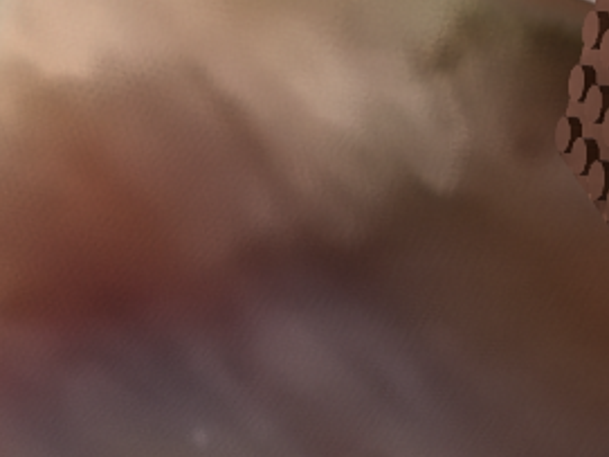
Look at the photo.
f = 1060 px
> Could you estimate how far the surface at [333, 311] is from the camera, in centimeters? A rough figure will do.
26 cm.
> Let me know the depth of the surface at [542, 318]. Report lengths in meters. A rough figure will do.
0.27 m.
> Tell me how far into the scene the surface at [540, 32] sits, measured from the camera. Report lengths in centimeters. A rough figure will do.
24 cm.
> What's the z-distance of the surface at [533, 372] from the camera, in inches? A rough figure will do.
11 in.
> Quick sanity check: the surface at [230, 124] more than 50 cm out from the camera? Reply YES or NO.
NO.
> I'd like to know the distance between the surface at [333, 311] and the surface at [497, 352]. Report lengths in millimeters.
42 mm.
